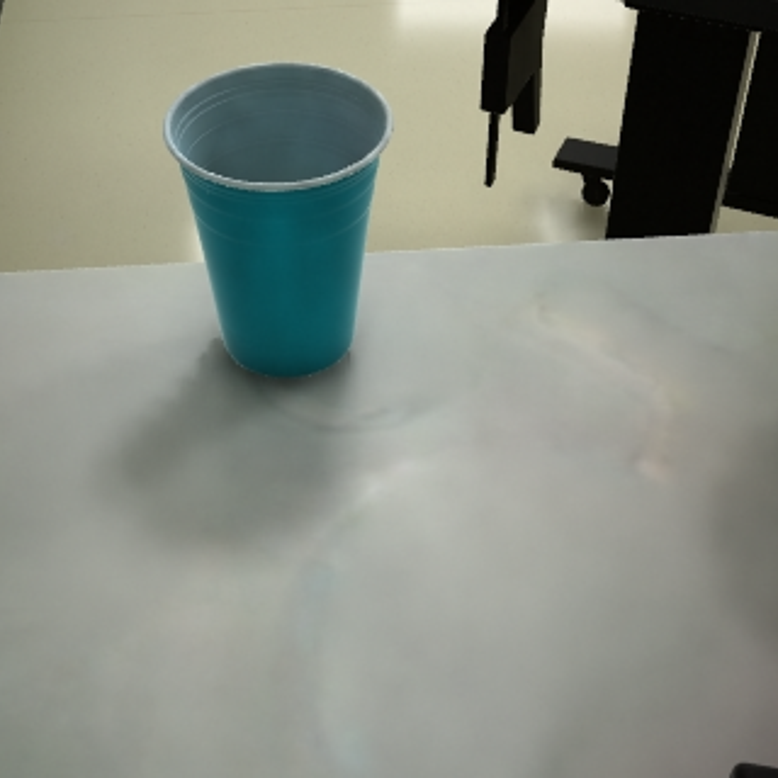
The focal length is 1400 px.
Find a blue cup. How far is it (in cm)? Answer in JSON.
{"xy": [285, 190], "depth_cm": 55.3}
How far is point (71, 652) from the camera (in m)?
0.532
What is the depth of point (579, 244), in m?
0.713
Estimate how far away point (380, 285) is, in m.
0.691
